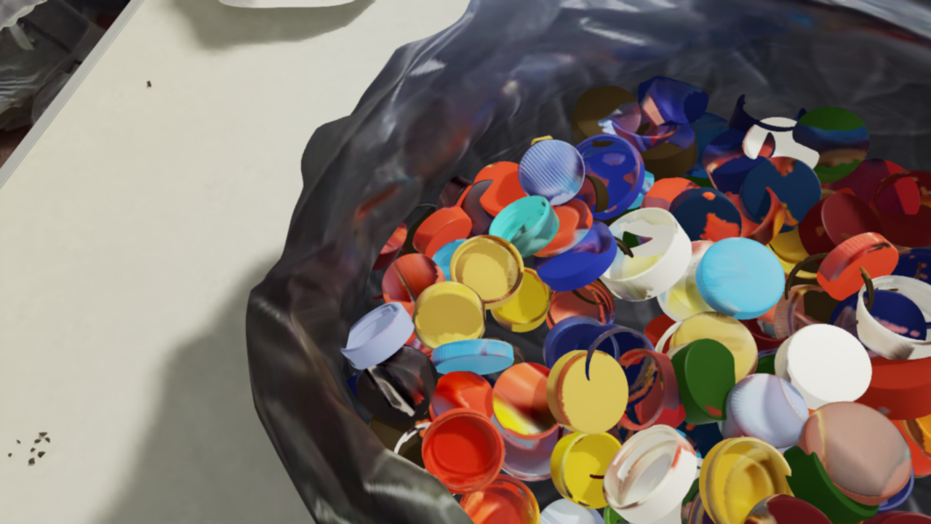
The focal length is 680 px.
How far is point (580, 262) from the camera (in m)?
0.250
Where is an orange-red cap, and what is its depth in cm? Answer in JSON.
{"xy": [838, 263], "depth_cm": 23.6}
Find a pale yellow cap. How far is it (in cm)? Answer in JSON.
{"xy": [594, 407], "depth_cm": 23.0}
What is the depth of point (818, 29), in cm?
24.2
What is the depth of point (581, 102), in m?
0.286
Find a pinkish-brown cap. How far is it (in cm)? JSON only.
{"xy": [881, 463], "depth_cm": 20.8}
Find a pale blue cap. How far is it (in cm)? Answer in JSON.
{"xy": [783, 413], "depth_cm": 22.1}
